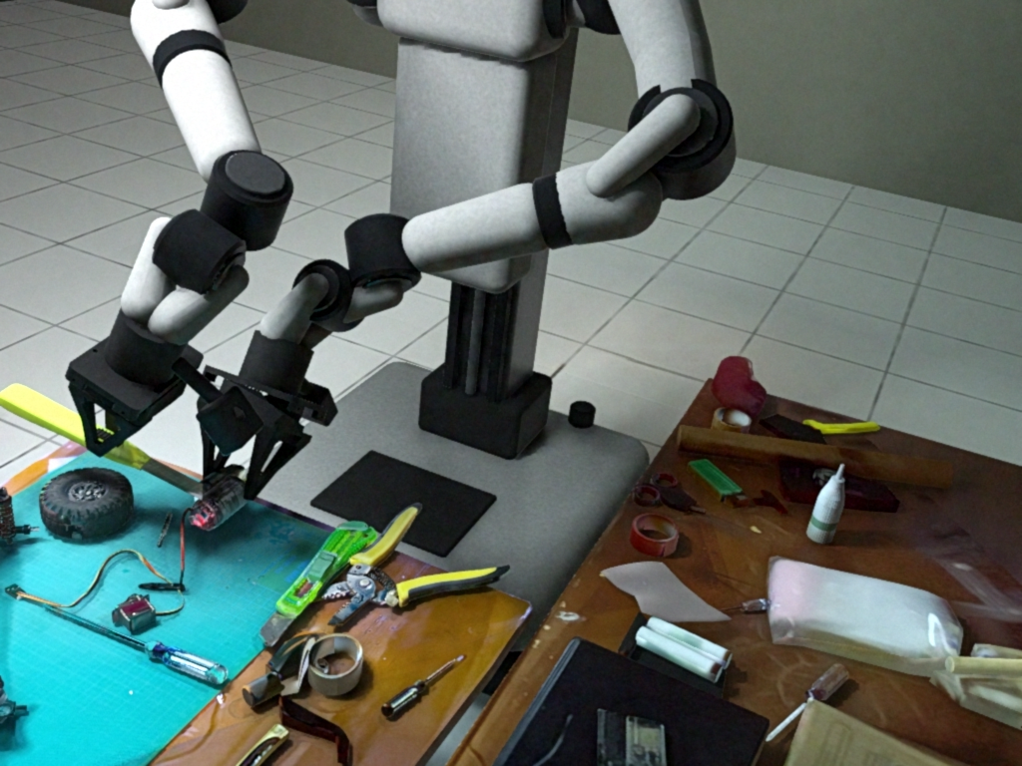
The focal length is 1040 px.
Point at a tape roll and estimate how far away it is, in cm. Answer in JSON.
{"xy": [325, 647], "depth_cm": 79.6}
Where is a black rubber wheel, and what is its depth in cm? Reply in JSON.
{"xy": [99, 509], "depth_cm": 87.7}
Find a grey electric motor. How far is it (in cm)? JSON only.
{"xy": [226, 498], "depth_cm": 91.3}
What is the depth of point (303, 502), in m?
1.341
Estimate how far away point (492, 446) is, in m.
1.477
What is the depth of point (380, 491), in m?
1.368
